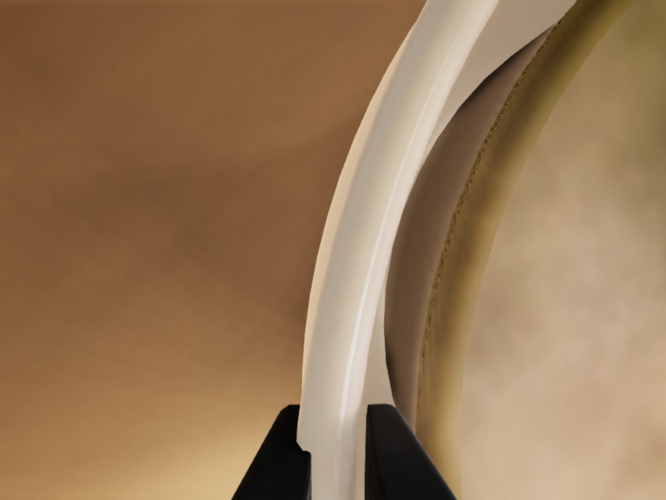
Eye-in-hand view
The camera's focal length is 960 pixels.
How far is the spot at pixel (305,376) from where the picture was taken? Around 9.2 centimetres.
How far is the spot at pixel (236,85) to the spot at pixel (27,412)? Around 7.4 centimetres.
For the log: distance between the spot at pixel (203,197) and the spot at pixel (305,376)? Around 10.2 centimetres.
